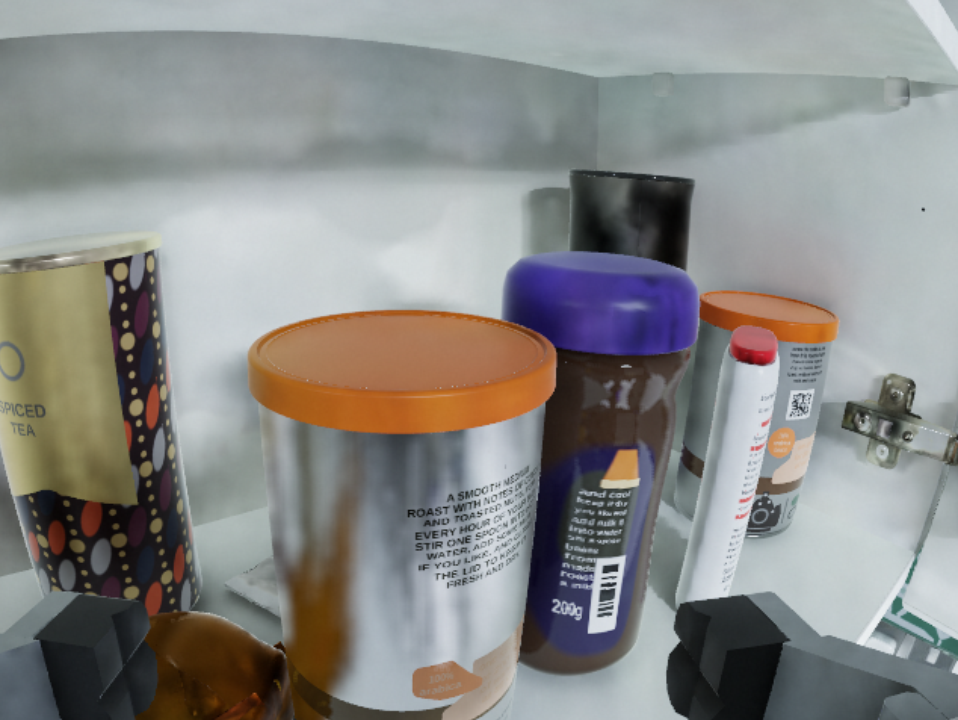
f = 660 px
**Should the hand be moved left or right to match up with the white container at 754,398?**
right

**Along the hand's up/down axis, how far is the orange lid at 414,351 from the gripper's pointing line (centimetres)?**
up by 4

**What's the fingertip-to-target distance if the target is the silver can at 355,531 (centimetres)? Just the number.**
5

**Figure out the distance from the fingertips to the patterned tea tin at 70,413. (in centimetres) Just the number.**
16

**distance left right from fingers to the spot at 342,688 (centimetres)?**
left by 2

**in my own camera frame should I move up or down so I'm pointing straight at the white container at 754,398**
up

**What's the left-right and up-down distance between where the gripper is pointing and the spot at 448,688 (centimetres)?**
right by 1, then down by 5

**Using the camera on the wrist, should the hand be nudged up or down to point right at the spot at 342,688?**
down

